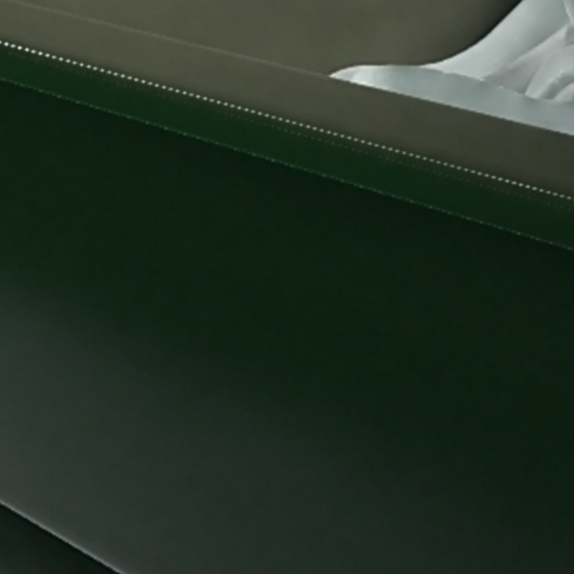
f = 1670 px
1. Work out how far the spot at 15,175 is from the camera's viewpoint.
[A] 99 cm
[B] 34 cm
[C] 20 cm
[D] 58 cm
C
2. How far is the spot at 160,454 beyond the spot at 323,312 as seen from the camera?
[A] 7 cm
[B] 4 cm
B
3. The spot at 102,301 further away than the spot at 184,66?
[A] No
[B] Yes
B
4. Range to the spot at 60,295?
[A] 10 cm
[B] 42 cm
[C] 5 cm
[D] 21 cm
D
